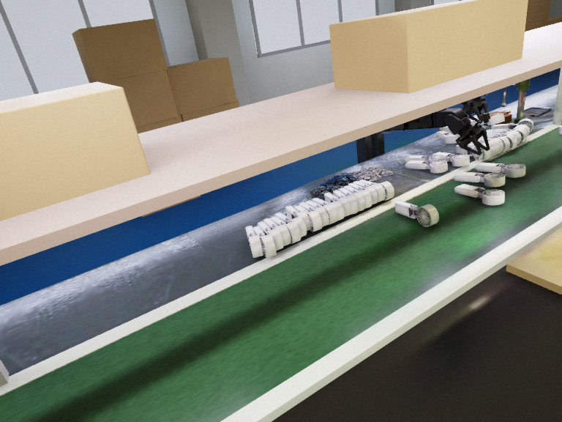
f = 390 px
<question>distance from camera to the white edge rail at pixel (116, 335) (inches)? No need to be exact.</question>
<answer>Approx. 39 in</answer>
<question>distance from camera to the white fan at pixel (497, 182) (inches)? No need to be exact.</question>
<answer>Approx. 55 in</answer>
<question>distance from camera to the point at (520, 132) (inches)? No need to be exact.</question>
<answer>Approx. 67 in</answer>
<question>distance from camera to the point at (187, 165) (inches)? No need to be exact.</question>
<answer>Approx. 24 in</answer>
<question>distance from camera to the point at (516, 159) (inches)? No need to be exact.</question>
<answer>Approx. 63 in</answer>
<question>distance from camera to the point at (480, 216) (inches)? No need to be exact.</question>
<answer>Approx. 49 in</answer>
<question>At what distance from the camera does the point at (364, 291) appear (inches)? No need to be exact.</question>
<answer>Approx. 40 in</answer>
